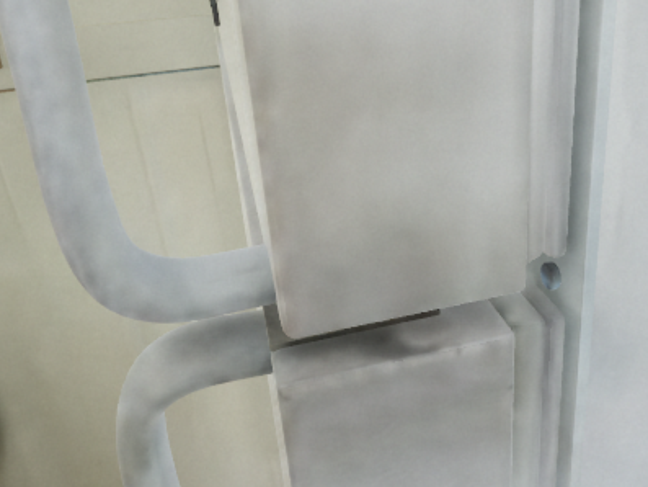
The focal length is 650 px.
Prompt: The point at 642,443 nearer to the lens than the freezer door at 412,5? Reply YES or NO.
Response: NO

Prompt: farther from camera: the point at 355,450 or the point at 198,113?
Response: point at 198,113

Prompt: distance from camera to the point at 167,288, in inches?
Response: 7.4

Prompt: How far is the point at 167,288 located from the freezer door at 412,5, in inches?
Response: 3.9

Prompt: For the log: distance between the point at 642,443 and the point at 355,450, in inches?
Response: 4.1

